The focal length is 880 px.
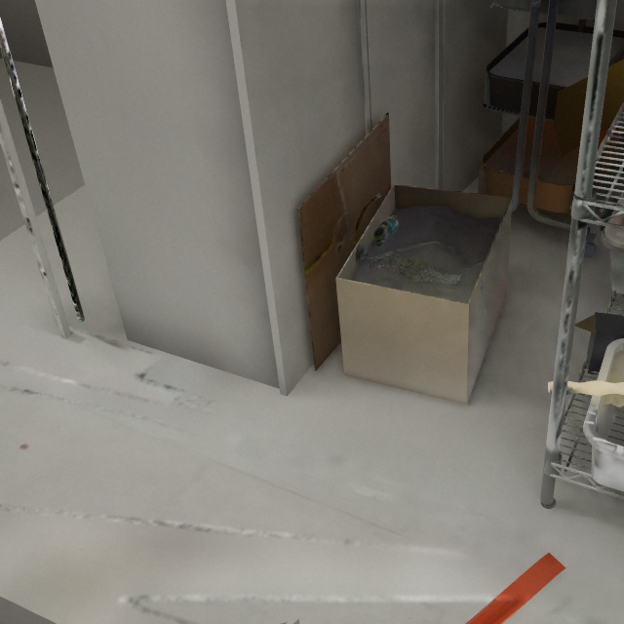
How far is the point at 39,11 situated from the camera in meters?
1.802

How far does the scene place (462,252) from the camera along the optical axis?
2115mm

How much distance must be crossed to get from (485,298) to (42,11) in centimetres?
114.2

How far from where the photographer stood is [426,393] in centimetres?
207.3

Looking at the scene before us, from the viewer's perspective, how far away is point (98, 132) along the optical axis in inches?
75.71

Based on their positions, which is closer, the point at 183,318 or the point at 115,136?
the point at 115,136

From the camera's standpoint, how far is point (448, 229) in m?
2.187

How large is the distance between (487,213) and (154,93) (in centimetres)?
90.4

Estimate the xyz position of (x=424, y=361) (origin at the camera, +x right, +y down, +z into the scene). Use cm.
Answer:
(25.7, 11.2, 201.2)

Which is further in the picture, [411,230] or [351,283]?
[411,230]

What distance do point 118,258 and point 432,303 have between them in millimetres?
782

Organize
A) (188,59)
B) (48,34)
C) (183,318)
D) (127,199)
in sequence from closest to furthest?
(188,59), (48,34), (127,199), (183,318)

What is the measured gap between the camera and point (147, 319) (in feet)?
7.334

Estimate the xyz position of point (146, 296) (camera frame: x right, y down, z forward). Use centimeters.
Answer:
(-40.9, -3.7, 218.3)

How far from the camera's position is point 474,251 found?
210.3 centimetres

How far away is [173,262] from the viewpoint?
205.7 cm

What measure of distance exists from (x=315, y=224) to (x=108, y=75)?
54.1 cm

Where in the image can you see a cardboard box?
(366, 300)
